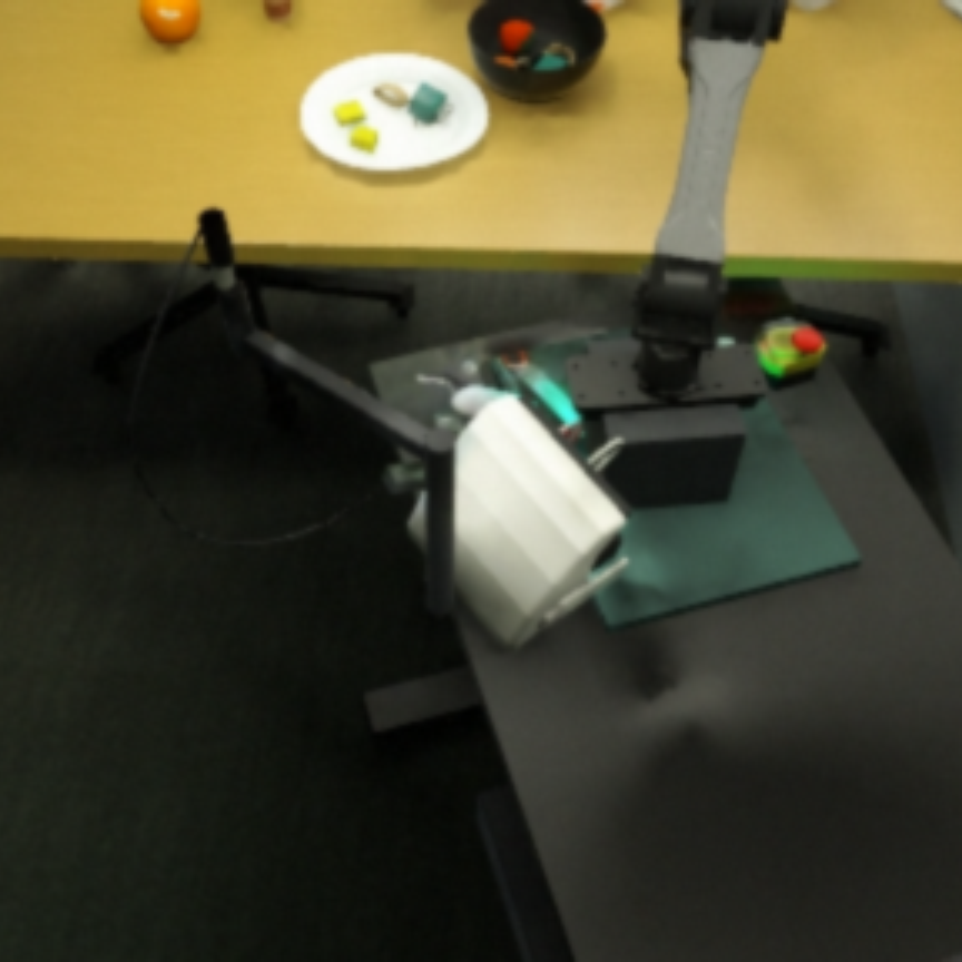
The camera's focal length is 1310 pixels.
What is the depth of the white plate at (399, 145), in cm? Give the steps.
Real size ≈ 22.6 cm
Opposite edges: (300, 111), (486, 111)
Size in pixels = 486 − 300 = 186 px
Distance = focal length × real size ÷ size in pixels = 1310 × 22.6 ÷ 186 = 159.2 cm
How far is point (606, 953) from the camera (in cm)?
113.3
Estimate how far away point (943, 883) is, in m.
1.173
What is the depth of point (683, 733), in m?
1.259
